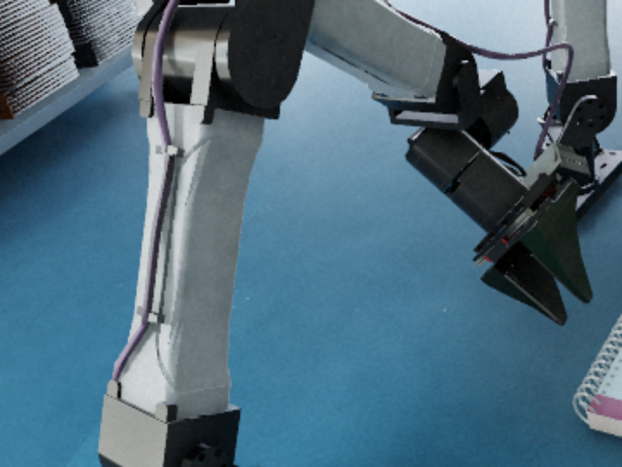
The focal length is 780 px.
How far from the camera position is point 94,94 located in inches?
72.82

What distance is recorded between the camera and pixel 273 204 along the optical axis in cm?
111.3

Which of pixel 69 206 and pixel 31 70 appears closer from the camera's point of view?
pixel 69 206

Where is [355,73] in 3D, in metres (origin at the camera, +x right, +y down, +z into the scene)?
(0.035, -0.126, 0.612)

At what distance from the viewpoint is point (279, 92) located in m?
0.49

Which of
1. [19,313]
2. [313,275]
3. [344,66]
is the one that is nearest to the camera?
[344,66]

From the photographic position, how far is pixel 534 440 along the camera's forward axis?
0.62 meters

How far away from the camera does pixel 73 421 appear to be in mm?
786

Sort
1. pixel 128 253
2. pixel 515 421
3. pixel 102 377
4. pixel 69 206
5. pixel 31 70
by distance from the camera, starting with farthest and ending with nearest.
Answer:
pixel 31 70 > pixel 69 206 > pixel 128 253 > pixel 102 377 > pixel 515 421

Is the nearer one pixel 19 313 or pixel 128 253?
pixel 19 313

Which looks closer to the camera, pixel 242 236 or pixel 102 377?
pixel 102 377

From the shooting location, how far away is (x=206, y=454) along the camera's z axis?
495 mm

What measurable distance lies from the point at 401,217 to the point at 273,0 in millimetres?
558

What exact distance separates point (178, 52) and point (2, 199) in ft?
3.30

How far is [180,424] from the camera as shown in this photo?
0.48 meters

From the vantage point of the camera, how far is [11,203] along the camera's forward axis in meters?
1.35

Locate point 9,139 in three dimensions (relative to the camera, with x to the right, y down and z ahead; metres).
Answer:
(-0.493, -0.154, 1.296)

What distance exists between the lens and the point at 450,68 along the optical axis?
0.65 m

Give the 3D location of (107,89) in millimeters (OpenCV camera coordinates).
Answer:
(-479, -341, 1863)

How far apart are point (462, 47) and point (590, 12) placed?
0.761 ft

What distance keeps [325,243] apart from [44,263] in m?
0.42

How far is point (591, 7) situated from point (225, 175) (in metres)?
0.51

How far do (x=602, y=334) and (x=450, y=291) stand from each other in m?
0.17
